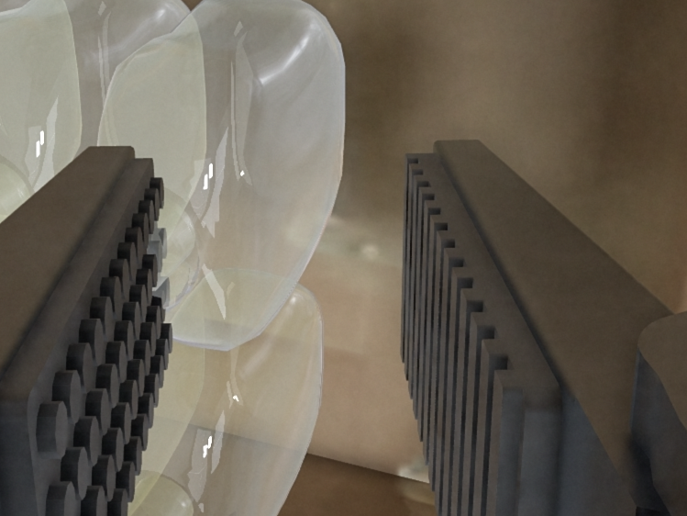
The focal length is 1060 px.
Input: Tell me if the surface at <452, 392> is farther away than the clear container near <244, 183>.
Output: No
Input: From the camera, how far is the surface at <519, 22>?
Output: 127 mm
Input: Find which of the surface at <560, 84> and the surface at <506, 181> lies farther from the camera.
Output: The surface at <560, 84>
